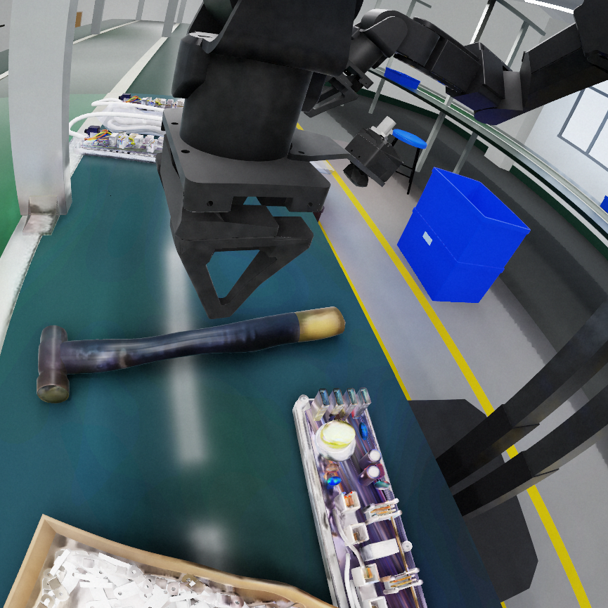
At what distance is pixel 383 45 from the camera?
41.2 centimetres

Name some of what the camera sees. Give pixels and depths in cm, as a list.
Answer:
- hammer [319, 326]: 33.1 cm
- shallow open-top box [20, 587]: 11.0 cm
- long narrow electronic strip [363, 568]: 18.3 cm
- power strip [98, 145]: 49.0 cm

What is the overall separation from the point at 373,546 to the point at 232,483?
0.103 m

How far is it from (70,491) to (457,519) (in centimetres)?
28.8

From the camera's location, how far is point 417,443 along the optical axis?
29.1cm

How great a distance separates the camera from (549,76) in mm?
392

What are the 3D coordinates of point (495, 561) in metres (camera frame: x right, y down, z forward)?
(0.457, 0.628, 0.651)

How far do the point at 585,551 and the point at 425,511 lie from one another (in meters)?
1.444

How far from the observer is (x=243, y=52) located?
112 mm

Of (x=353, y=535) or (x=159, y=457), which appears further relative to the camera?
(x=159, y=457)

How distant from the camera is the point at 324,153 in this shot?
179 mm

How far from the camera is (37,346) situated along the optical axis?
251 millimetres

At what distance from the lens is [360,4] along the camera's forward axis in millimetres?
114

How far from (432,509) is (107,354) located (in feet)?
0.912

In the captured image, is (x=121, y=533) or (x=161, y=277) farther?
(x=161, y=277)

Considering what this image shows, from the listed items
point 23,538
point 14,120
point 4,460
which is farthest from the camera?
point 14,120

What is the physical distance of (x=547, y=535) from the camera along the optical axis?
3.100 feet

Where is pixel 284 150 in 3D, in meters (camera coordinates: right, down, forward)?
(-0.010, -0.073, 0.163)
